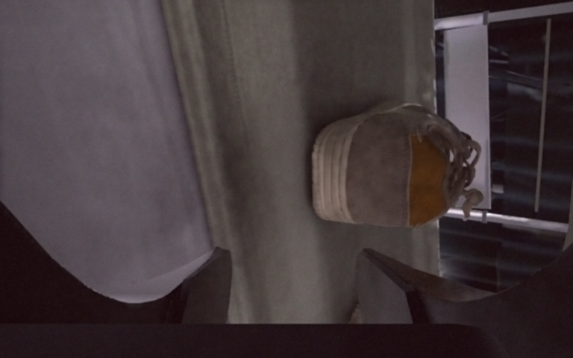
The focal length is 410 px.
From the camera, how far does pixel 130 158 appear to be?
0.141m

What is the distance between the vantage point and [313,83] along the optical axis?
0.736 ft

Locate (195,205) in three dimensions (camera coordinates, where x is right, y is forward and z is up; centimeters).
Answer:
(-3.7, 16.6, -1.1)

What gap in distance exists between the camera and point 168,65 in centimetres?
15.0

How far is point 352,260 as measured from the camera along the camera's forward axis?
0.914 ft

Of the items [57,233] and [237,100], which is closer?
[57,233]

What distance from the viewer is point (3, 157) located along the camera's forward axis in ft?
0.363

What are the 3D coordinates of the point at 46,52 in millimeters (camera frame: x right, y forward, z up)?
(-69, 117, 36)

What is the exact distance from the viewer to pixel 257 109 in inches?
7.34

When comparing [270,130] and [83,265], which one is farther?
[270,130]

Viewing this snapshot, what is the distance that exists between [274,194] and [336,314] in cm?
11.0

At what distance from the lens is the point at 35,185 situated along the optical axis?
0.386ft

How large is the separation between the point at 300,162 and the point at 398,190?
0.179 ft

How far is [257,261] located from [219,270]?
2.62 inches

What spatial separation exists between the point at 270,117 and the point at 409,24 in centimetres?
18.3

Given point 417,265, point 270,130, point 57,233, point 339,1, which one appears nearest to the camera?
point 57,233

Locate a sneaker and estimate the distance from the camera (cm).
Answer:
(367, 172), 20.0 cm

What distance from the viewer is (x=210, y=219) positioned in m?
0.164
